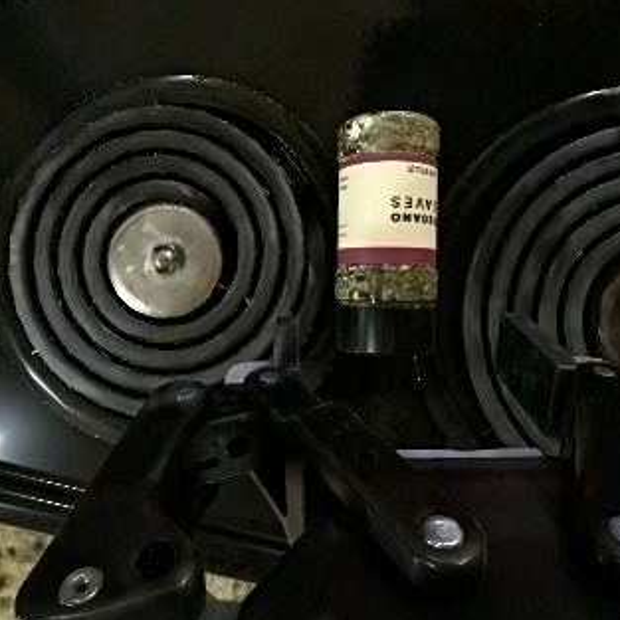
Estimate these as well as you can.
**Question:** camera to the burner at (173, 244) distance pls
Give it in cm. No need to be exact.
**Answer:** Around 24 cm

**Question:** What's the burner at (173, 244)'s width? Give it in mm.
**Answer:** Around 144 mm

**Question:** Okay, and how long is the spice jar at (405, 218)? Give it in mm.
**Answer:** Around 81 mm

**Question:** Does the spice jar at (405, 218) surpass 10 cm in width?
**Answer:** No

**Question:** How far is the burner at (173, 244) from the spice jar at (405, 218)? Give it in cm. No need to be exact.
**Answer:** Around 11 cm

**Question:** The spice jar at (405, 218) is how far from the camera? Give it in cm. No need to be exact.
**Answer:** Around 21 cm

